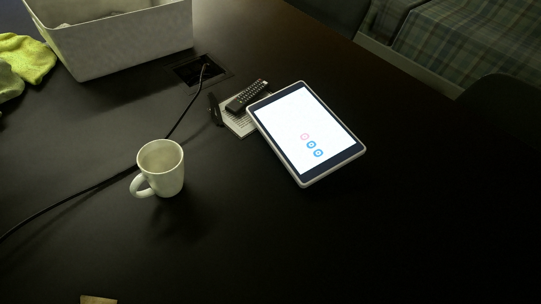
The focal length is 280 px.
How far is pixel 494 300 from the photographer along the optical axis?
55.2 centimetres

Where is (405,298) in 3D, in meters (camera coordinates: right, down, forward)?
(0.253, 0.275, 0.532)

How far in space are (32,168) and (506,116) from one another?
57.36 inches

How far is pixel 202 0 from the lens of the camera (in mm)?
1155

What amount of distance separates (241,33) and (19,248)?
0.875 metres

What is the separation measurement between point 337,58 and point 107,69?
741 mm

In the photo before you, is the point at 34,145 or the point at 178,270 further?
the point at 34,145

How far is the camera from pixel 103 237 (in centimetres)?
52.7

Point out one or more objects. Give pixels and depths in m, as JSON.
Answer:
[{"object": "black remote control", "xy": [258, 86], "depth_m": 0.828}, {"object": "black cable", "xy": [88, 188], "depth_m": 0.570}, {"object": "white cup", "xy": [162, 165], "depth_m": 0.596}, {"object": "white tablet", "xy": [303, 152], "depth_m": 0.662}]

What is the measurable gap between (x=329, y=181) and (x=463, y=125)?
1.718 ft

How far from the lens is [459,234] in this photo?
0.633 metres

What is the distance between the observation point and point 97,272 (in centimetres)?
49.0

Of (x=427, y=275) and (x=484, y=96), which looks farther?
(x=484, y=96)

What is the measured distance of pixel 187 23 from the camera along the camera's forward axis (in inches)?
33.66

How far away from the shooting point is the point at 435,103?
931mm

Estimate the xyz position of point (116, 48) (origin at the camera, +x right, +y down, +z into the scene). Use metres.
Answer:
(-0.415, -0.278, 0.760)

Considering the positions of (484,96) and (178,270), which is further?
(484,96)

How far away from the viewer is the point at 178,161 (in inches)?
22.95
